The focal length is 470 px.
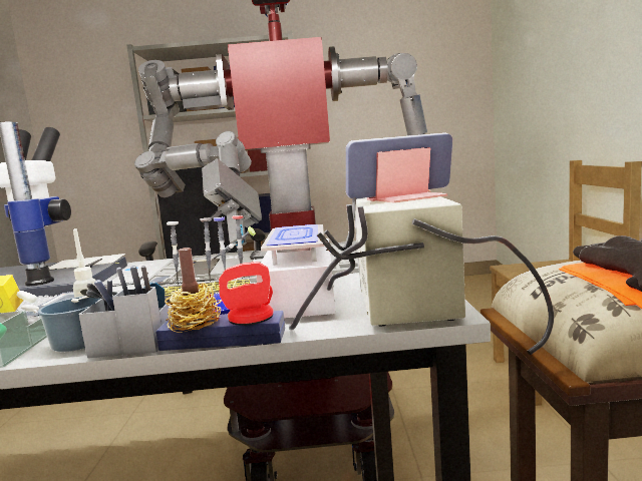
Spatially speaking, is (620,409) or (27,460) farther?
(27,460)

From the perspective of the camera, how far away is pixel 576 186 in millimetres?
2040

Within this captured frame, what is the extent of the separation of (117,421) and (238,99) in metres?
1.463

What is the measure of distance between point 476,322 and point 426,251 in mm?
111

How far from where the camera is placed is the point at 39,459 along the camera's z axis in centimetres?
175.7

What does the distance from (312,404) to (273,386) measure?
0.178 meters

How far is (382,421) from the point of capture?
1142 millimetres

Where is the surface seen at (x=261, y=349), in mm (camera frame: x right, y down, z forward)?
(-73, 133, 574)

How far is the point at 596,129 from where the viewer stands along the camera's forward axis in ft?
6.472

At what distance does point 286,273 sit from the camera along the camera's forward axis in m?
0.636

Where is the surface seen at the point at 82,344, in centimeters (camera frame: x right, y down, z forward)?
(-30.8, 13.4, 60.9)

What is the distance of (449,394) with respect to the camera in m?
0.623

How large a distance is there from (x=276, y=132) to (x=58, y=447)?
149.9 cm

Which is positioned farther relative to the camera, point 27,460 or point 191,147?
point 27,460

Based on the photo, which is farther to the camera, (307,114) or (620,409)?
(307,114)

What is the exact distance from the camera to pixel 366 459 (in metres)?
1.379

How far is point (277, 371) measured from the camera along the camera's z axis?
63.1 cm
